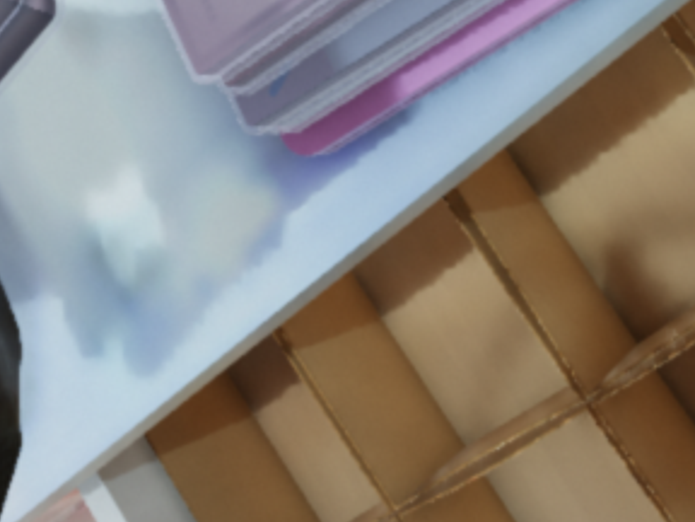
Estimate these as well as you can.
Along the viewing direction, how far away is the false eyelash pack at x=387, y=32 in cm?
26.7cm

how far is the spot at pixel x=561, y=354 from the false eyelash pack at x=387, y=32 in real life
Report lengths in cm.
17.6cm

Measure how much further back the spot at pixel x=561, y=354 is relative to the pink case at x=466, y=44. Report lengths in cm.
10.1cm

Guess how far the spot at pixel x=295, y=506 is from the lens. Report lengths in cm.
56.0cm

